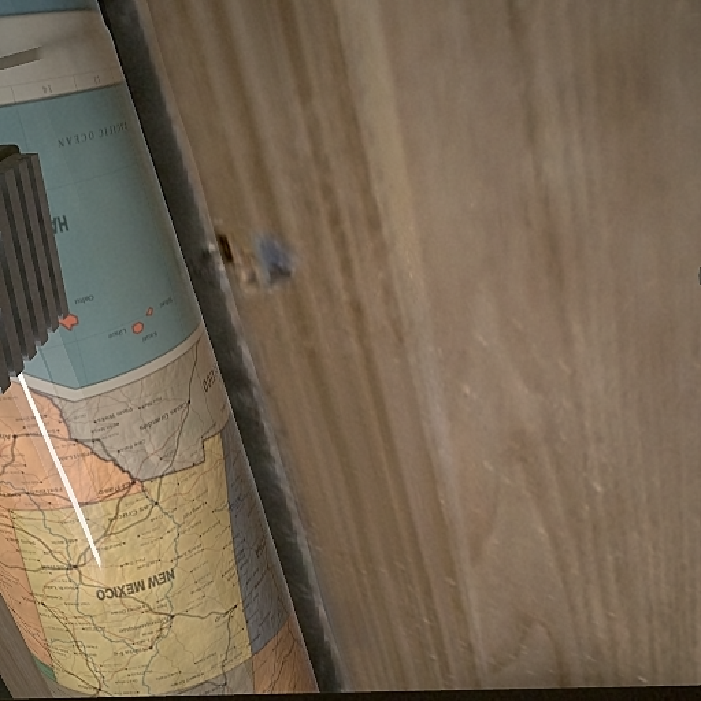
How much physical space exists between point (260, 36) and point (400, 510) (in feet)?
0.543

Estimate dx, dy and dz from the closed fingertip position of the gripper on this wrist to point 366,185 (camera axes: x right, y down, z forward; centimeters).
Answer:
(0.1, -2.5, 12.1)

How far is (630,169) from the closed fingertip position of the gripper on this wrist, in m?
0.110

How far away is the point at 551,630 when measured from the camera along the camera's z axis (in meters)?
0.300

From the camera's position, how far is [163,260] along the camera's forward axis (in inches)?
9.65

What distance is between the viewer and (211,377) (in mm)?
270

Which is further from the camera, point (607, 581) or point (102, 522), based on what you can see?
point (607, 581)

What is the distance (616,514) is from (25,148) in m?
0.198

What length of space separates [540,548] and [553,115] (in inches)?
5.71

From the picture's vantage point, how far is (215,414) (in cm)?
27.0

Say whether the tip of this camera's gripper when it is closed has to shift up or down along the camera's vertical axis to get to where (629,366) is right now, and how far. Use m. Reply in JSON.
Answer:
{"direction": "down", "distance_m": 0.026}

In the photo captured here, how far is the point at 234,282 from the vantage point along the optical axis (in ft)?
0.930

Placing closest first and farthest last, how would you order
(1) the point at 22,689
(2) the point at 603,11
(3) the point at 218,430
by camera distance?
(2) the point at 603,11 < (3) the point at 218,430 < (1) the point at 22,689

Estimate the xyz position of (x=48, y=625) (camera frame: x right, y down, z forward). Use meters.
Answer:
(-0.095, 0.086, 0.266)

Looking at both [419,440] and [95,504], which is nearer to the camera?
[95,504]

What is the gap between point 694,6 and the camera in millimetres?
183

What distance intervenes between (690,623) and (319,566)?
0.460 ft

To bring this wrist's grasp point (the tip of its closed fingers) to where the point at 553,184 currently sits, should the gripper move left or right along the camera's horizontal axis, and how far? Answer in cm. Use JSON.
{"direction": "right", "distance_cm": 4.9}

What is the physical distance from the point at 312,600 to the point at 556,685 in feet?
0.337

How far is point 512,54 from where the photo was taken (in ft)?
0.673

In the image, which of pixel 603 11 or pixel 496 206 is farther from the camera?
pixel 496 206

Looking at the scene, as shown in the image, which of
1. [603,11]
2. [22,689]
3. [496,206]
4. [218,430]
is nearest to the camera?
[603,11]

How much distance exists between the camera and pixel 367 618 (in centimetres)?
34.3

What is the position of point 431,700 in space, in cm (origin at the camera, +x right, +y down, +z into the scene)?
(0.2, 1.0, 2.4)

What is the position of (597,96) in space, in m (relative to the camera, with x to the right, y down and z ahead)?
(0.059, -0.061, 0.201)

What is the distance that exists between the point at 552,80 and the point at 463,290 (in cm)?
6.5

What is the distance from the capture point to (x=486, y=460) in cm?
27.3
